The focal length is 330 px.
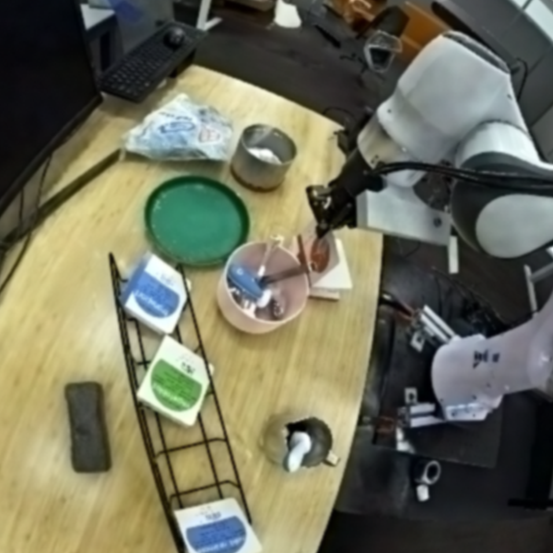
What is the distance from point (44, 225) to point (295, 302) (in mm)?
443

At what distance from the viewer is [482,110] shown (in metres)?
0.239

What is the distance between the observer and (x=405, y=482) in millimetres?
557

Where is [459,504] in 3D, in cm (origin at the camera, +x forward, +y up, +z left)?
(58.0, -53.2, -47.7)

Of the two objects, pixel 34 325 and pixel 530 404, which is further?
pixel 530 404

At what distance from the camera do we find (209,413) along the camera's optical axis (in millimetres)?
438

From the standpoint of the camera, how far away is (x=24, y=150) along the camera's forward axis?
1.218 ft

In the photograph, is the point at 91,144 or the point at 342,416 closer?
the point at 342,416

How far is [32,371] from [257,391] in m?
0.343

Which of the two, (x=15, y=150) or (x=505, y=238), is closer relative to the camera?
(x=505, y=238)

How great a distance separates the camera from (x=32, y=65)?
0.313m

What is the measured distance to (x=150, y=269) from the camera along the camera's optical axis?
0.449 m

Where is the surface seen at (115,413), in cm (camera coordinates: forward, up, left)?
(38.7, -19.3, 21.8)

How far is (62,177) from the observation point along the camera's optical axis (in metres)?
0.499

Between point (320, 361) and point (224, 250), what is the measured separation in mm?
250

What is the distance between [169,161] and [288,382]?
470mm

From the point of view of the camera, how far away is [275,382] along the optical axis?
1.624ft
